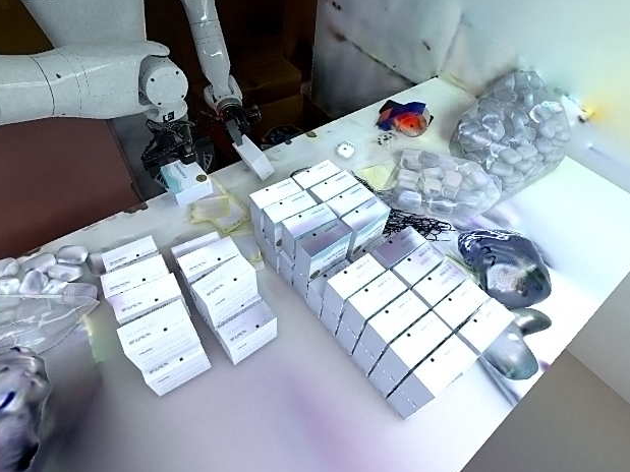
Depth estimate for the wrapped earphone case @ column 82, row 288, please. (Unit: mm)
749 millimetres.
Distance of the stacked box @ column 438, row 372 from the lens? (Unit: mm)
555 millimetres.
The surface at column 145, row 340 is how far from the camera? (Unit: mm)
550 millimetres.
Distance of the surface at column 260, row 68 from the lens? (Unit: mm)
1771 millimetres.
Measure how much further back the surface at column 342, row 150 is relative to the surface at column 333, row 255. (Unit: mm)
367 millimetres.
